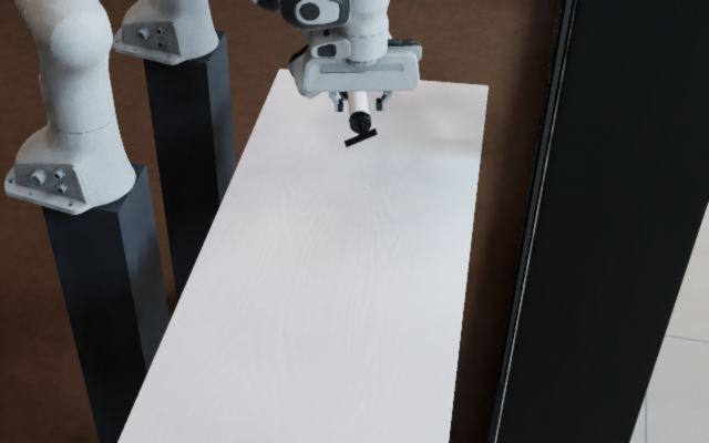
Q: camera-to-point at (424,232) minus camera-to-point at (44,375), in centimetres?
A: Roughly -72 centimeters.
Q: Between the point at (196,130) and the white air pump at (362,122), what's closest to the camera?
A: The white air pump at (362,122).
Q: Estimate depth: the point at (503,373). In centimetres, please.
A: Roughly 230 centimeters.
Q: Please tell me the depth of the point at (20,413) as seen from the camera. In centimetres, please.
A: Roughly 235 centimeters.
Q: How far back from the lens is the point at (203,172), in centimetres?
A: Roughly 222 centimeters.
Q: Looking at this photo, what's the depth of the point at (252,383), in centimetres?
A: Roughly 145 centimeters.
